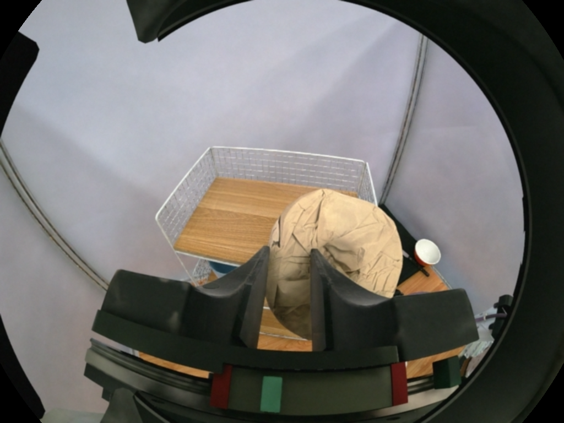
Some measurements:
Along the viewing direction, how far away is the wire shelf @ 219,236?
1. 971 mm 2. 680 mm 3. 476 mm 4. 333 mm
4
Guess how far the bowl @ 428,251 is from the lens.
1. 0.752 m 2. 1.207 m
1
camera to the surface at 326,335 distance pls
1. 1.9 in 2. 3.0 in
2
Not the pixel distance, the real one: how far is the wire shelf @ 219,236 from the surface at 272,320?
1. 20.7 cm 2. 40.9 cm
2
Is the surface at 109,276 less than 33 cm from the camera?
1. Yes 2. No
2
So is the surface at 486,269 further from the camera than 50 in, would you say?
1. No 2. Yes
1
